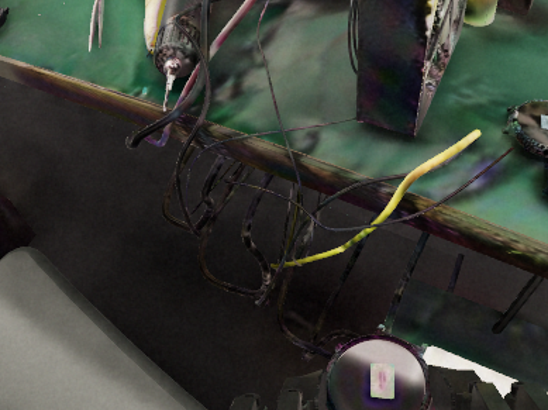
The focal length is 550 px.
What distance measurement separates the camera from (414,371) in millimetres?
211

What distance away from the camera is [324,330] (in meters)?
1.04

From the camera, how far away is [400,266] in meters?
1.10

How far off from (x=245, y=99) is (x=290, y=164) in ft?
0.20

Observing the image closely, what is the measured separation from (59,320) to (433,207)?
2.347 ft

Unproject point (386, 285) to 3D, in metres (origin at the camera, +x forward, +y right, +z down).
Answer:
(1.083, 0.228, 0.163)

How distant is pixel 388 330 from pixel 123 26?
326 millimetres

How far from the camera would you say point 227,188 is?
500mm

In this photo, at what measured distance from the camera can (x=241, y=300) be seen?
110.8 cm

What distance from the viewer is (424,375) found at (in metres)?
0.21

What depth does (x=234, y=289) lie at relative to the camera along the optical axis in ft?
1.46

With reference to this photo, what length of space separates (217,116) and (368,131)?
0.323ft

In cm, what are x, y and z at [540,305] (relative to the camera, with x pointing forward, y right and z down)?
(100.4, 53.8, 20.2)

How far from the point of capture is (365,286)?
1.09 metres

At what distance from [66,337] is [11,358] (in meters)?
0.11

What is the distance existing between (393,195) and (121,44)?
0.26m

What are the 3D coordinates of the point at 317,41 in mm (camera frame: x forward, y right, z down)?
(389, 30, -120)

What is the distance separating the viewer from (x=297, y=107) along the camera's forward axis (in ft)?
1.14
